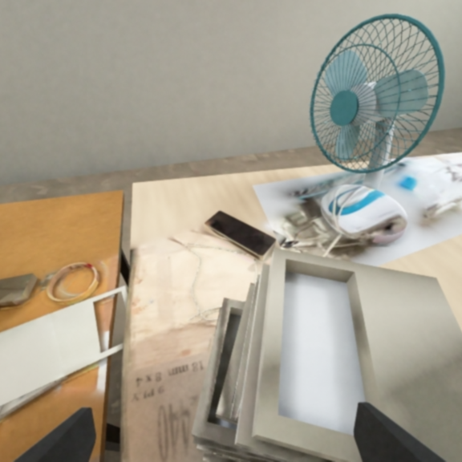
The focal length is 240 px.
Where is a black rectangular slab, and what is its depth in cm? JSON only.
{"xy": [230, 226], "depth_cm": 55.2}
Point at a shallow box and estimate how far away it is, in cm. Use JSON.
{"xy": [245, 423], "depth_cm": 13.0}
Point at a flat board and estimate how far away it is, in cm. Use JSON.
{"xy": [22, 348], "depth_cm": 38.4}
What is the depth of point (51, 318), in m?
0.419
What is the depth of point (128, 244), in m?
1.676
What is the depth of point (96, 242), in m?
0.560
